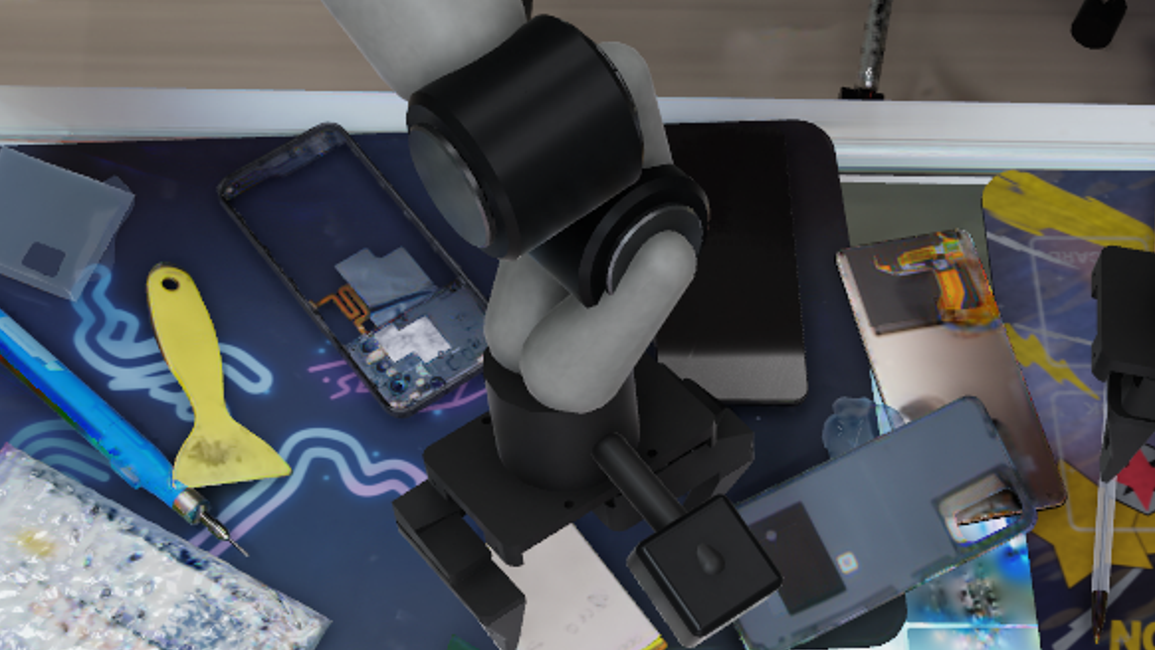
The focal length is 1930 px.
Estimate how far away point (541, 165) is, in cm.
61.6
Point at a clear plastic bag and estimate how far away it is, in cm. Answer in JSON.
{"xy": [24, 218], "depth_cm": 96.0}
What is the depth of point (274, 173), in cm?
97.9
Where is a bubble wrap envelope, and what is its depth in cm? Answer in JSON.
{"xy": [173, 613], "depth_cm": 87.6}
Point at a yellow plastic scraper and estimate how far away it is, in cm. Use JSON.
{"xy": [207, 442], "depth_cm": 90.9}
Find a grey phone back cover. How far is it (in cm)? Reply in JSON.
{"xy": [882, 538], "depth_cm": 90.4}
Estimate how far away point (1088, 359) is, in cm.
95.9
